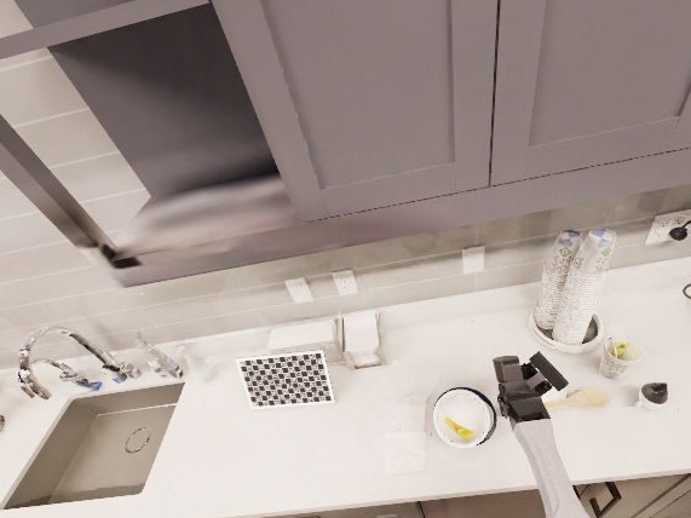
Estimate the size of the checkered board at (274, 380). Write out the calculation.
Actual size ≈ 30.5 cm
Endpoints: (243, 384), (328, 375)
Apparent size = √((328 − 243)² + (384 − 375)²) = 85 px
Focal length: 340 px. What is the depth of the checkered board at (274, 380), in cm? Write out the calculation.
Depth = focal length × actual size ÷ apparent size = 340 × 30.5 ÷ 85 = 122.0 cm
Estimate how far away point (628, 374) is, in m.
1.042
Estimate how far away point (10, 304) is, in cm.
120.9
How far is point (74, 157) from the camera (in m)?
0.869
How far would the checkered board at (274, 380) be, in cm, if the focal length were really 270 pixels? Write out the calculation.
Depth = focal length × actual size ÷ apparent size = 270 × 30.5 ÷ 85 = 96.9 cm
